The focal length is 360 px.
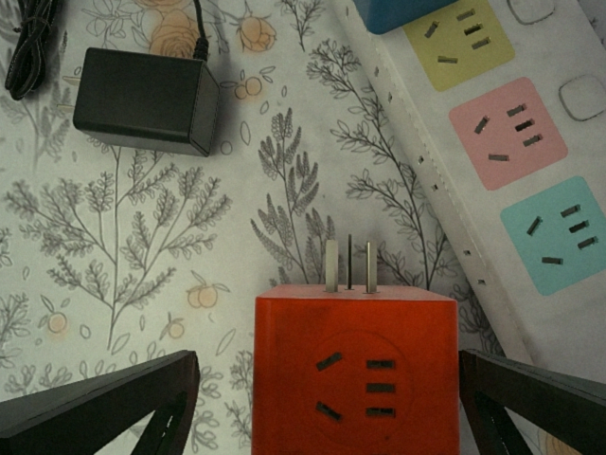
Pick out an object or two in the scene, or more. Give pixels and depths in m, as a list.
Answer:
- red plug adapter (347,348): 0.101 m
- black power adapter (132,106): 0.148 m

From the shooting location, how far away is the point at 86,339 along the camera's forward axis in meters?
0.168

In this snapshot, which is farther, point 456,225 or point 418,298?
point 456,225

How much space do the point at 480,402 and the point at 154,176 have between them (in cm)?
15.8

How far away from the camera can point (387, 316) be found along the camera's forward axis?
0.101 meters

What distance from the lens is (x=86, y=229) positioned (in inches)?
6.81

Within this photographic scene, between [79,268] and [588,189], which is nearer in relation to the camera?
[588,189]

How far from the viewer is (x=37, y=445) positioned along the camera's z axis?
57 millimetres

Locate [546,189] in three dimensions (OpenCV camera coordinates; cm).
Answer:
(8.9, -1.4, 13.0)

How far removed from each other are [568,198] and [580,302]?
3.7 cm

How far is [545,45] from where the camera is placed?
0.441 feet

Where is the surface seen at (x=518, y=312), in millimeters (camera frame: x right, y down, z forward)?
(77, 30, 127)

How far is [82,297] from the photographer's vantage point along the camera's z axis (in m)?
0.170

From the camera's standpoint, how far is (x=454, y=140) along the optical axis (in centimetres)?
13.4

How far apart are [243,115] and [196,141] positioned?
3.0 cm

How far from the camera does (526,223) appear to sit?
12.9 centimetres

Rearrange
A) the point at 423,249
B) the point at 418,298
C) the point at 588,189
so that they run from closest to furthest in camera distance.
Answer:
the point at 418,298 → the point at 588,189 → the point at 423,249

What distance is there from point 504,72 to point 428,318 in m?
0.100
